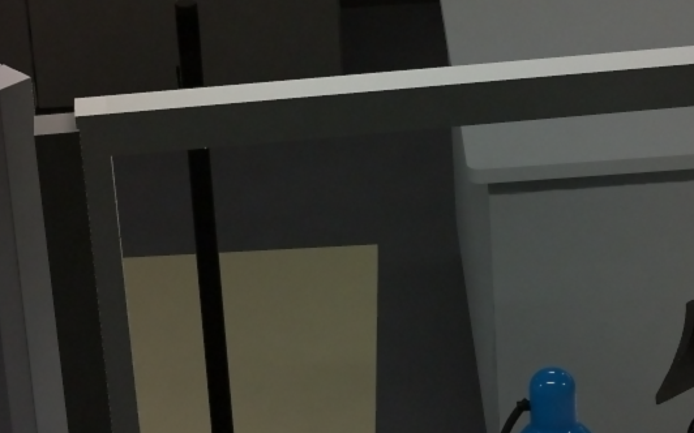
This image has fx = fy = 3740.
Query: I need to know if the point at (46, 174) is closer than 1 m to the camera. (Y/N)
Result: N
Query: Between the point at (624, 210) and the point at (309, 94), what's the distance?
Result: 2.86 m
Query: Give me the depth of the point at (63, 262).
Result: 2.69 m
Query: Which one is more distant from the lens: the point at (309, 94) or the point at (624, 210)?
Result: the point at (624, 210)
